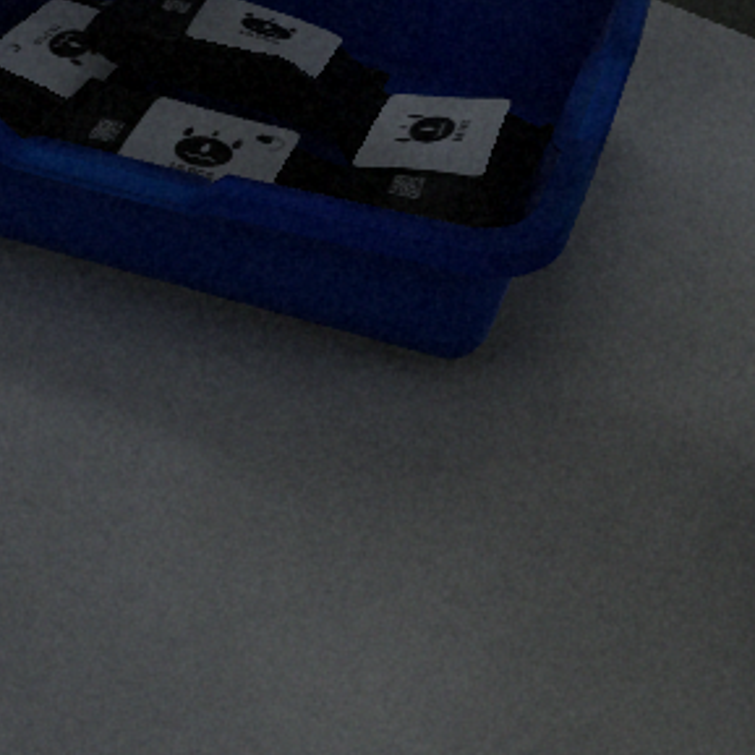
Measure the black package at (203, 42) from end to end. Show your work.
Actual size ~ 12.9 cm
Edge pixels: (102, 8), (367, 99)
Size in the image = sqrt((367 - 102)**2 + (99 - 8)**2) = 280 px
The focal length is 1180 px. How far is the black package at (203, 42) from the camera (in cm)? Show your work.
Depth = focal length * actual size / size in the image = 1180 * 12.9 / 280 = 54.4 cm
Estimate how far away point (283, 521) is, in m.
0.39
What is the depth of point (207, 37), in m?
0.52
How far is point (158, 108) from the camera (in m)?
0.50
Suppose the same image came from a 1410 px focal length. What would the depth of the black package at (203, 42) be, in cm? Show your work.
Depth = focal length * actual size / size in the image = 1410 * 12.9 / 280 = 65.0 cm
